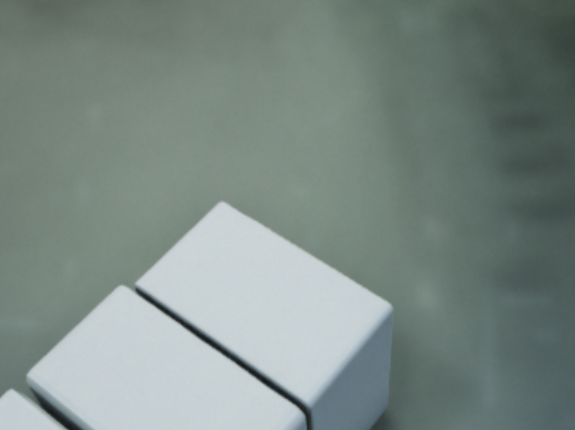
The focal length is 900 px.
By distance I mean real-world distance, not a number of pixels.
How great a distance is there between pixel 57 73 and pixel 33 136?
0.070 feet

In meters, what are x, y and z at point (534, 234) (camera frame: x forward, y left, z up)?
(0.188, -0.052, -0.004)

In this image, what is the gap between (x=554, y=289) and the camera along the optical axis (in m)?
0.180

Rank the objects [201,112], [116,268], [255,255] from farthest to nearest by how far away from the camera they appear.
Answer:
[201,112] → [116,268] → [255,255]

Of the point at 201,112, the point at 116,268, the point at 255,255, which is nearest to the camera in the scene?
the point at 255,255

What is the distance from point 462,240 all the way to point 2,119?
11.4 cm

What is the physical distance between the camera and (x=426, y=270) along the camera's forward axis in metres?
0.185

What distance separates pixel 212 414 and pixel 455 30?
13.8 cm

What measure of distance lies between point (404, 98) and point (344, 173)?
0.027 m

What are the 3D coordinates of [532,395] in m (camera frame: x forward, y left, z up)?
(0.166, -0.046, -0.034)

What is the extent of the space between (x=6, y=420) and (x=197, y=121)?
0.335 ft

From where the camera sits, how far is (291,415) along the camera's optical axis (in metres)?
0.126

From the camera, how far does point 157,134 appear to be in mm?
213

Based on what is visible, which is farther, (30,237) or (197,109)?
(197,109)

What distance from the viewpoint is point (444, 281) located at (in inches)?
7.18

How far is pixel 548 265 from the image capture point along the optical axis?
18.3 centimetres

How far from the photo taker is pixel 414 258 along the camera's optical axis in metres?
0.187

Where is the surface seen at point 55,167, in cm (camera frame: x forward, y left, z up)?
(20.8, 5.3, 1.1)

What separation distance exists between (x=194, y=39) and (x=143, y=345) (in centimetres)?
11.8

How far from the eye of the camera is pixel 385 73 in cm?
22.1

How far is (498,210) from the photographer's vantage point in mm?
193

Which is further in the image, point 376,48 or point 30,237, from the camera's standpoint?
point 376,48

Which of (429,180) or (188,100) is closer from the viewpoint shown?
(429,180)
